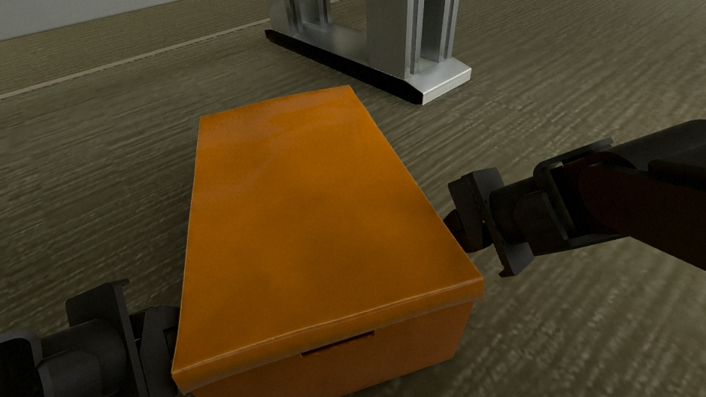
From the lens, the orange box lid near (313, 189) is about 14 inches away.
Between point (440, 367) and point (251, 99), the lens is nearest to point (440, 367).
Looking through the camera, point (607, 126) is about 27 inches away.
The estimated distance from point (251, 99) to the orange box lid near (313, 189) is 25 inches.
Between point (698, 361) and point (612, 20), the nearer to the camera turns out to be point (698, 361).
